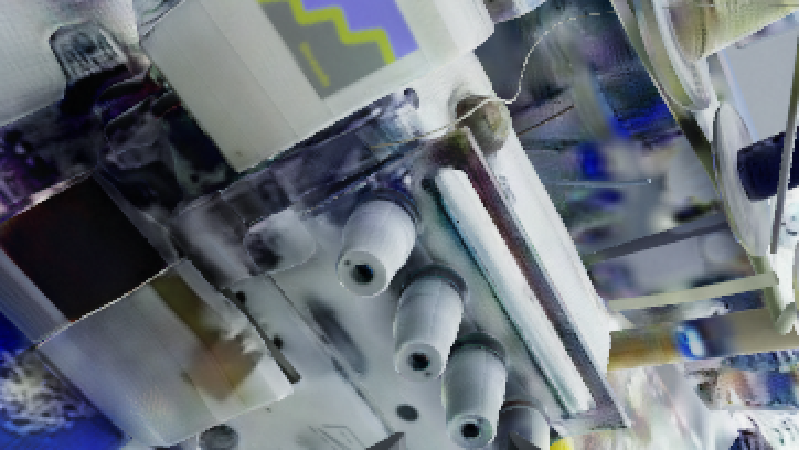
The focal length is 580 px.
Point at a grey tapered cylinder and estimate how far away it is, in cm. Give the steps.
Location: (484, 380)
Endpoints: (462, 447), (481, 333)
Size in the image = sqrt((481 - 462)^2 + (447 - 333)^2) = 116 px
True size: about 4.4 cm
Distance from the camera = focal length * true size / size in the image = 580 * 4.4 / 116 = 22.0 cm
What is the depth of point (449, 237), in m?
0.211
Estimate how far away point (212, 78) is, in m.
0.171
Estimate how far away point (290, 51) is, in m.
0.162
